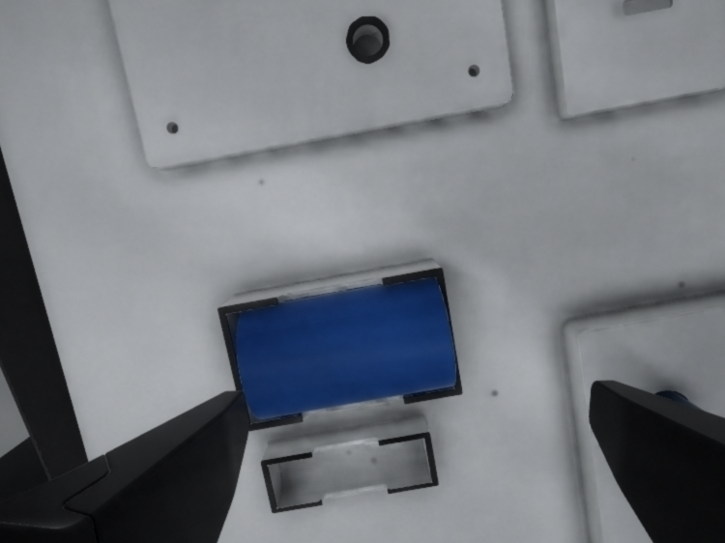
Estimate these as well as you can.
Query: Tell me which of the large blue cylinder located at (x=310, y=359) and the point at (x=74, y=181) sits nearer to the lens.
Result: large blue cylinder located at (x=310, y=359)
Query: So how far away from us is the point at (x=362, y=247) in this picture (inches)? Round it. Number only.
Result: 6
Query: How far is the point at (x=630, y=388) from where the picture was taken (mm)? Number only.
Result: 99
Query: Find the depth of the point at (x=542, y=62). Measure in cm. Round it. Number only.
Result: 16
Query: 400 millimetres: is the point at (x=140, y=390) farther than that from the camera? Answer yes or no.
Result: No
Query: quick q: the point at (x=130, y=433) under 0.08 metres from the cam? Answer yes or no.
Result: No
